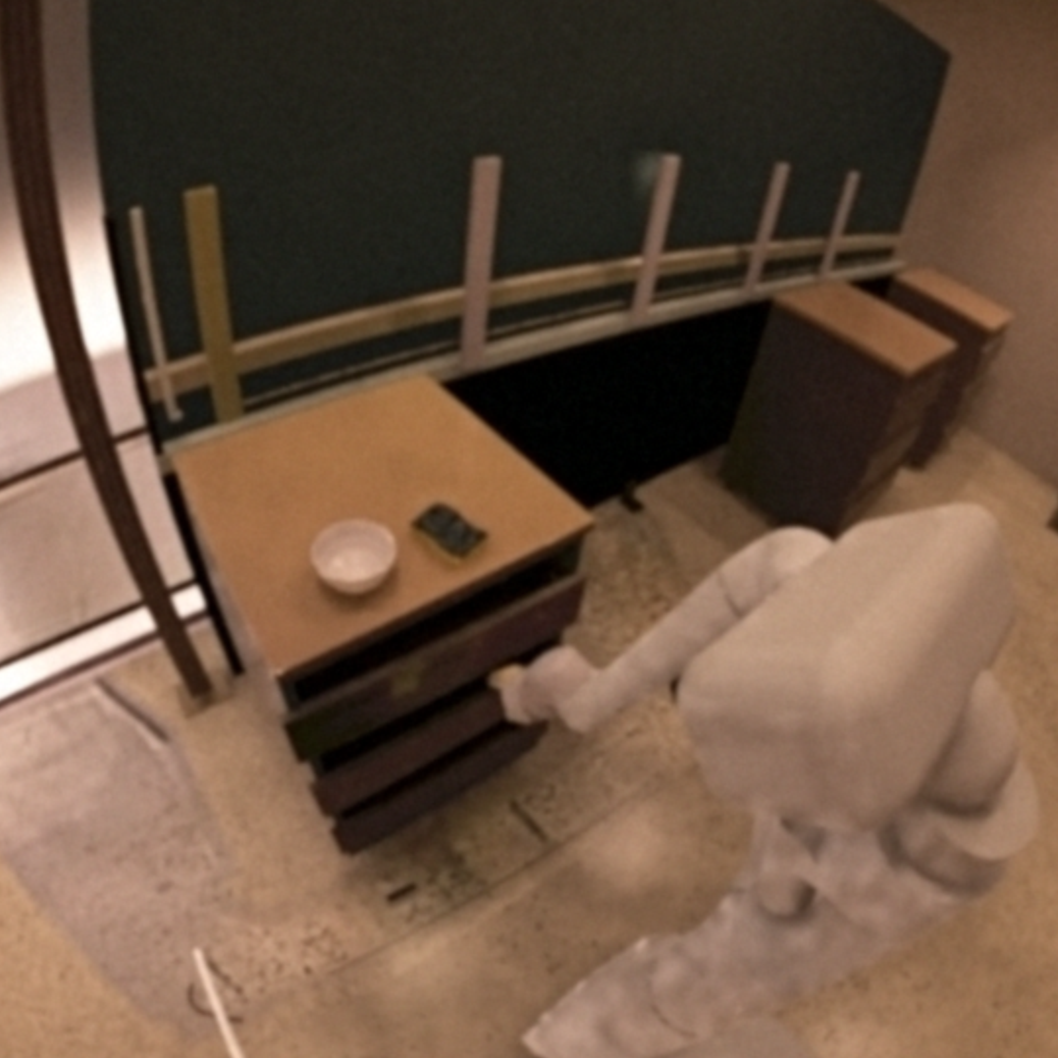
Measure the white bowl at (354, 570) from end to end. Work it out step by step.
True size ≈ 12.2 cm
Opposite edges: (312, 556), (394, 556)
Size in the image = 394 - 312 = 82 px
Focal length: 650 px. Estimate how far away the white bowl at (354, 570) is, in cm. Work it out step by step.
Distance = focal length * true size / size in the image = 650 * 12.2 / 82 = 96.7 cm
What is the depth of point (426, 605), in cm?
92.6
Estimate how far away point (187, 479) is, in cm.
104.7
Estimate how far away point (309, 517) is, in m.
1.020
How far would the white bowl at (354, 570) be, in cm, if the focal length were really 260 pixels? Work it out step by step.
Distance = focal length * true size / size in the image = 260 * 12.2 / 82 = 38.7 cm
